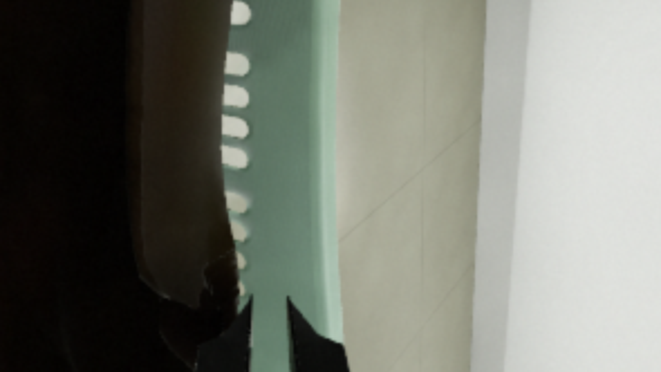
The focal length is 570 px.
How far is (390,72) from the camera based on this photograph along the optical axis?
934 mm

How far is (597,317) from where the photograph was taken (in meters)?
1.41

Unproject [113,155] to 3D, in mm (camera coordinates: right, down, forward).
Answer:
(-94, -14, 235)

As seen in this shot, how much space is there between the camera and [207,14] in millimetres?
134

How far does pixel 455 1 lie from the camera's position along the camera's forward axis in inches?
42.37

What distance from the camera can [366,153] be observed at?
929 mm

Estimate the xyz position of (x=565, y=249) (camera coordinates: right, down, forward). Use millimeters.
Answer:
(513, 130, 1373)

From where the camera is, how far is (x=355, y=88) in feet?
2.80

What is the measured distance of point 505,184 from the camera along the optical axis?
137.0 cm

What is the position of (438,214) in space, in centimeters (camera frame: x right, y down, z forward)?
(21.6, 4.9, 124.2)

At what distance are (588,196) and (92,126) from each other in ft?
4.03

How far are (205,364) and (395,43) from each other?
33.54 inches

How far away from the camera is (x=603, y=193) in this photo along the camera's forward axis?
126.6 cm

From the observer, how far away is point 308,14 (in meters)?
0.21

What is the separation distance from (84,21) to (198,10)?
0.13 metres
